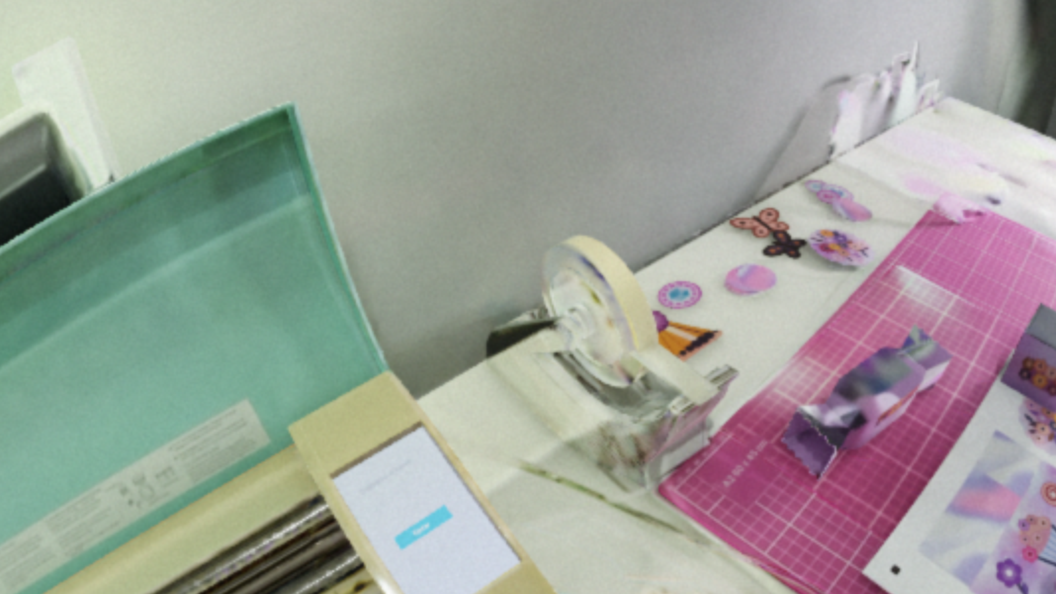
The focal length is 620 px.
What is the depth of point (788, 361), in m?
0.523
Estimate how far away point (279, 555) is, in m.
0.316
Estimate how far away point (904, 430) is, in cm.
45.6
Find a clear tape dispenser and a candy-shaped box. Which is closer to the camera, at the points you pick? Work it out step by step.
Clear tape dispenser: at (538, 367), depth: about 46.6 cm
Candy-shaped box: at (841, 428), depth: about 41.5 cm
Comparison: 41.5 < 46.6
Closer to the camera: candy-shaped box
